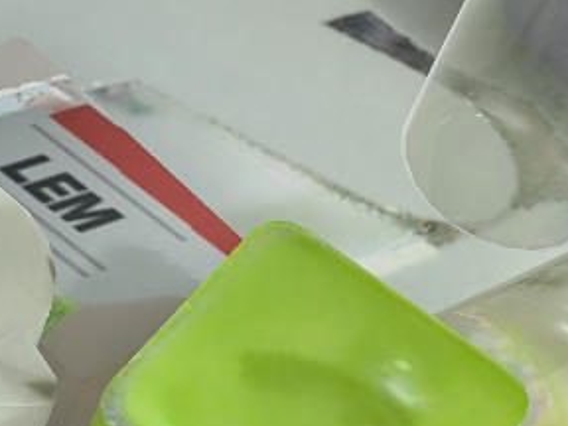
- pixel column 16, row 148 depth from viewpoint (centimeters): 39.2
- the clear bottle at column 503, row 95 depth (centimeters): 41.1
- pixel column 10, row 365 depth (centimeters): 31.5
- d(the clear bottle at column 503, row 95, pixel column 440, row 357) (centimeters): 7.5
